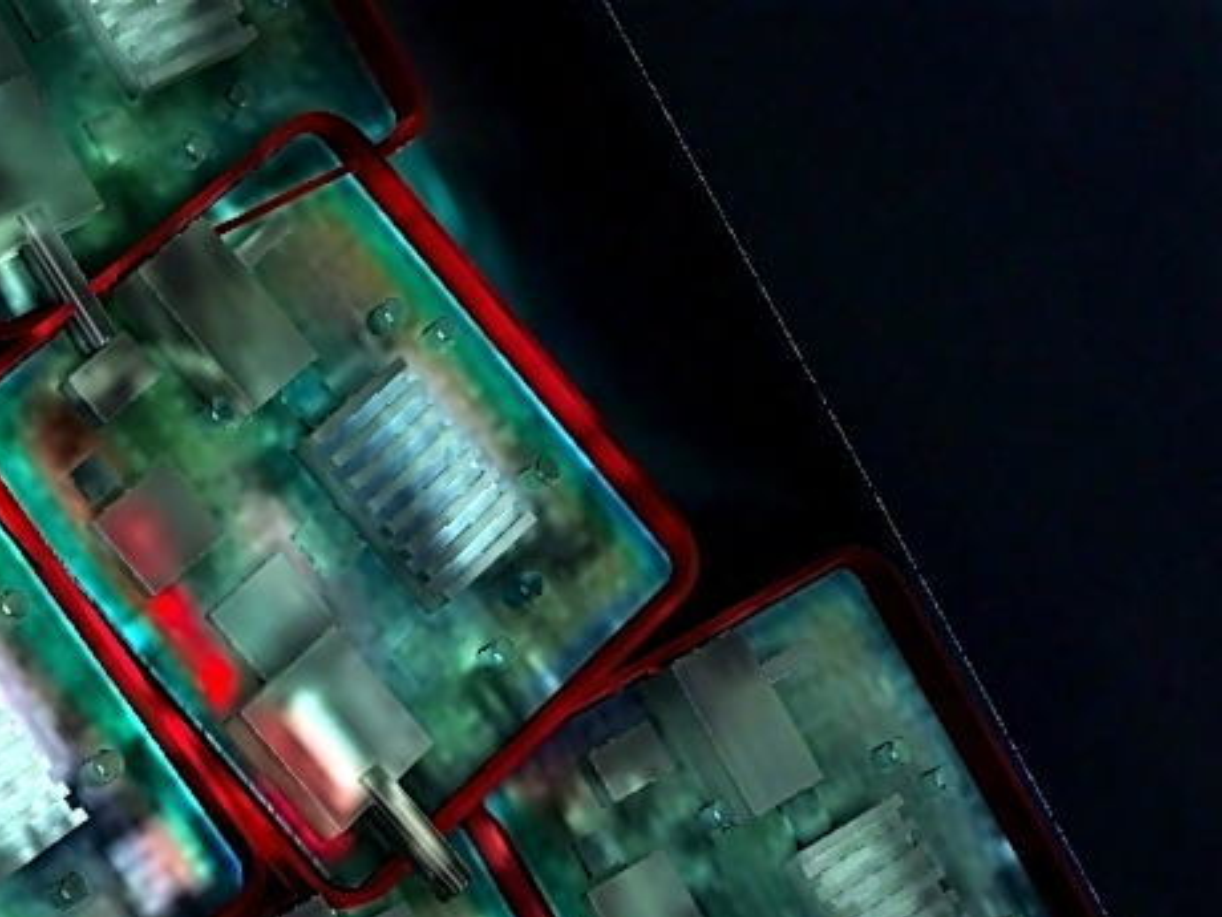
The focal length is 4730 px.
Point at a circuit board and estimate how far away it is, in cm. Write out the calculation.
Pixel: (418, 493)
Edge pixels: (128, 276), (510, 735)
Span in the image = √((510 − 128)² + (735 − 276)²) = 597 px
Actual span ≈ 12.1 cm
Depth = focal length × actual span / span in the image = 4730 × 12.1 / 597 = 95.9 cm
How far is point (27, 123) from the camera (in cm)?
93.9
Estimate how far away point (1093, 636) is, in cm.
161.9
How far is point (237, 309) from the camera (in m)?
0.941
